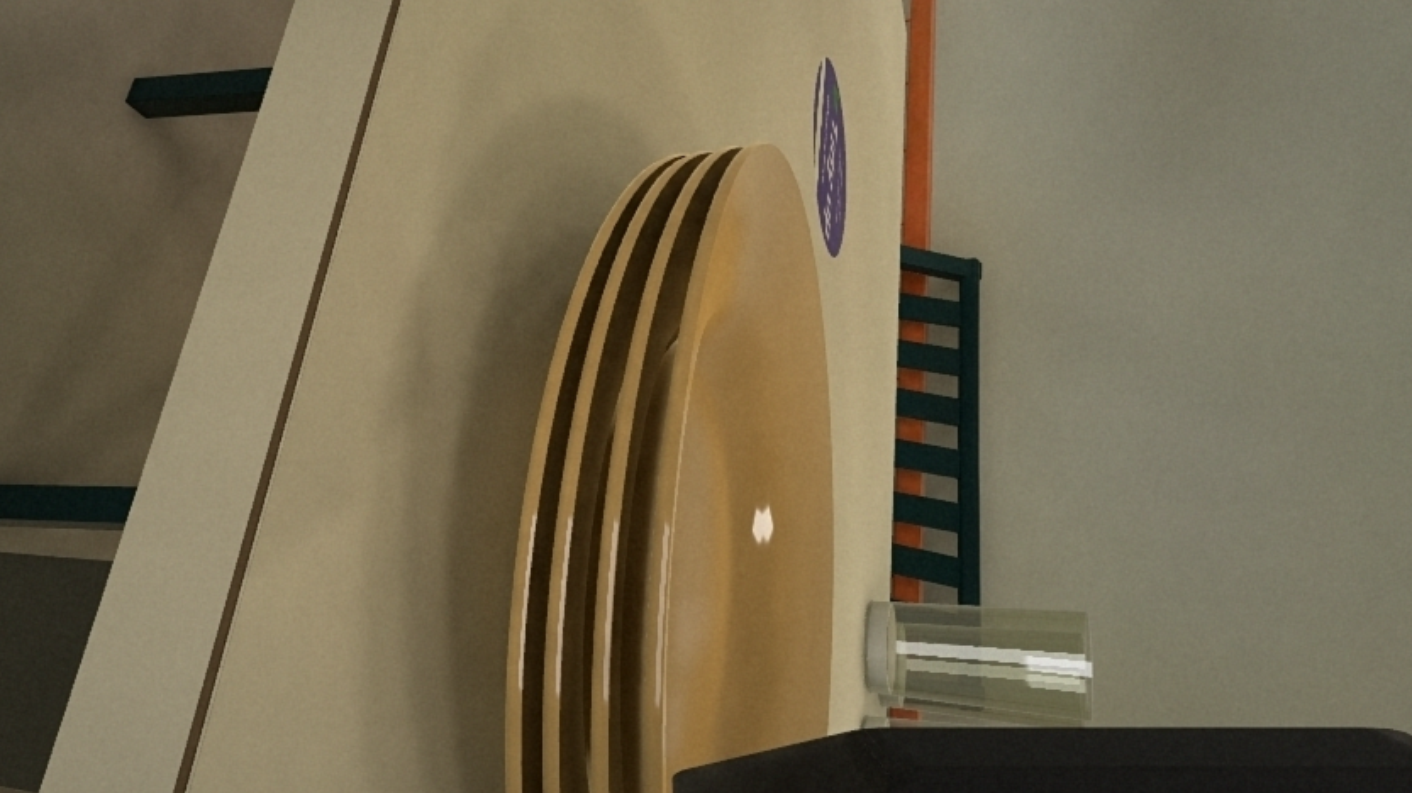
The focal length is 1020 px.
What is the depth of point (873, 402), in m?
0.800
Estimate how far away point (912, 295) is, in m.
1.205
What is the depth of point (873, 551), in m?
0.784
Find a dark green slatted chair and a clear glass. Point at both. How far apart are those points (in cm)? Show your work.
Dark green slatted chair: at (968, 449), depth: about 113.6 cm
Clear glass: at (945, 639), depth: about 69.6 cm
Difference in the image plane: about 17.4 cm
Depth difference = 113.6 - 69.6 = 44.0 cm
Straight-line distance = sqrt(difference in the image plane^2 + depth difference^2) = sqrt(17.4^2 + 44.0^2) = 47.3 cm
